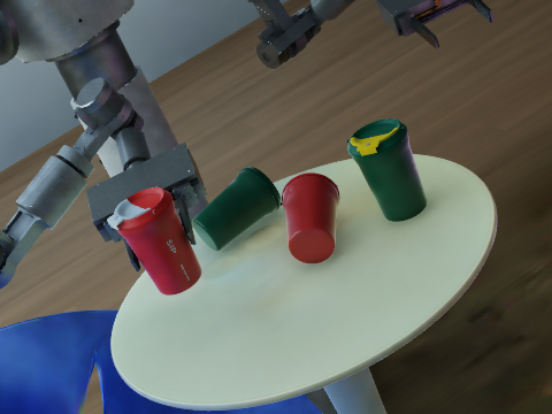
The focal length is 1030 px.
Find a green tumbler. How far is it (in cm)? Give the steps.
Pixel: (395, 171)
Edge pixels: (371, 191), (418, 172)
Size in pixels = sqrt((418 - 371)^2 + (191 - 172)^2) = 51 px
Real size ≈ 7.2 cm
Distance = focal length * real size / size in pixels = 1030 * 7.2 / 51 = 145.4 cm
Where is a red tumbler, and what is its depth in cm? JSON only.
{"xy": [176, 273], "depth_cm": 139.9}
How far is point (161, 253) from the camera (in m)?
1.38
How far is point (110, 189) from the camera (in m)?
1.52
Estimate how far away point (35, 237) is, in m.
1.59
